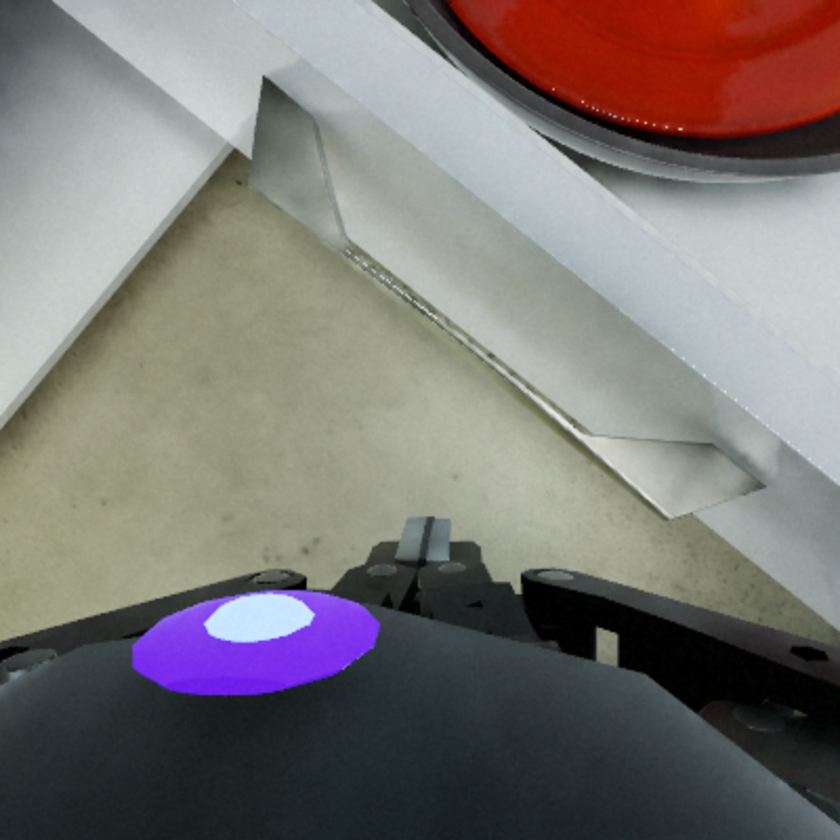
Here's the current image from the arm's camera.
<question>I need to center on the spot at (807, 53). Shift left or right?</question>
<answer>From what I can see, right.</answer>
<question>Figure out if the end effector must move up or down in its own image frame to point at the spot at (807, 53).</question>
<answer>Shift up.</answer>
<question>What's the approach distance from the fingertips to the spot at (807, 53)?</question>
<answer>The spot at (807, 53) is 0.143 metres ahead.</answer>
